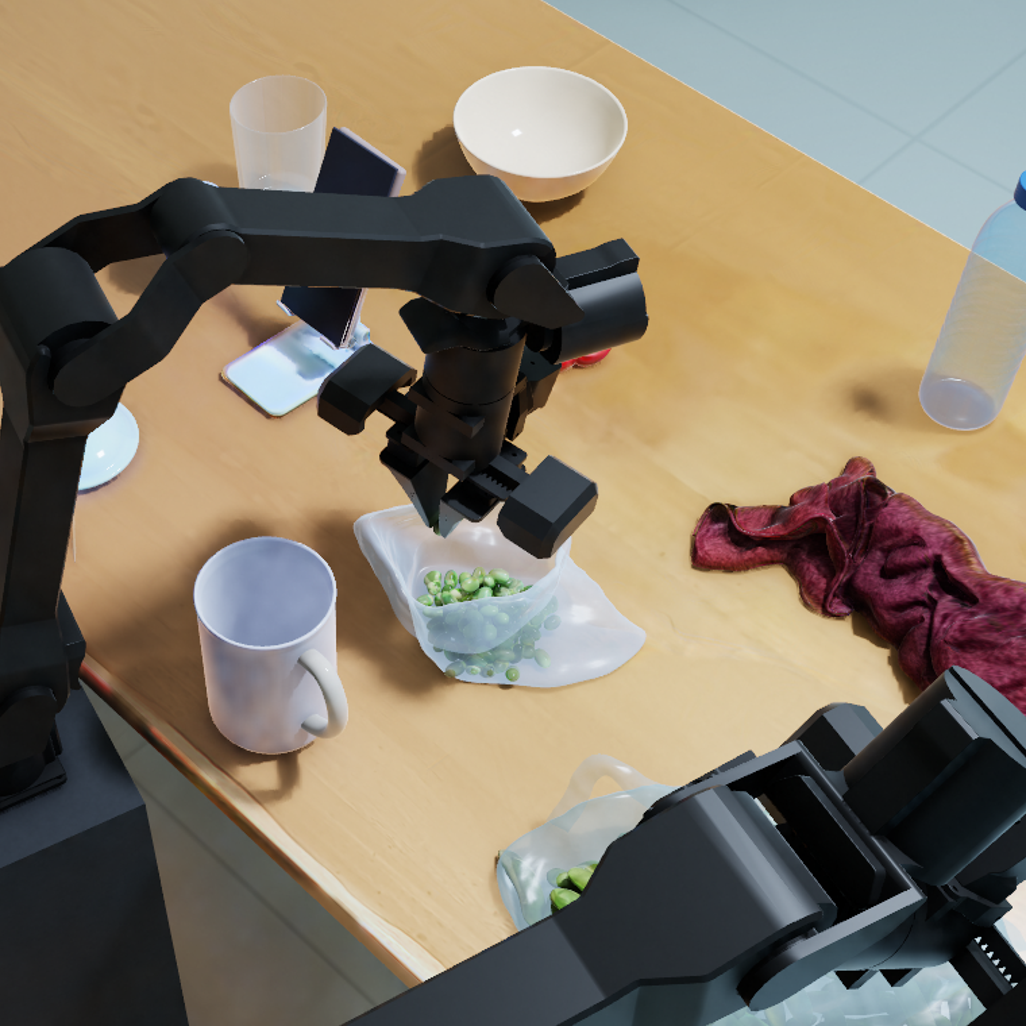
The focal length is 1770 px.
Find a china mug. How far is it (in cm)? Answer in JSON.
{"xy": [285, 633], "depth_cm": 120.3}
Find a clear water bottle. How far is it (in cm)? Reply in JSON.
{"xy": [968, 367], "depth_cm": 130.0}
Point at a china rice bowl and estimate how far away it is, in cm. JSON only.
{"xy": [543, 150], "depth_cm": 153.0}
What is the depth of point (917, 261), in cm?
146.6
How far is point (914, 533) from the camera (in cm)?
122.6
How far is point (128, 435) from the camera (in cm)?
133.1
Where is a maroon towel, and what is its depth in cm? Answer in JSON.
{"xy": [839, 571], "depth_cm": 124.6}
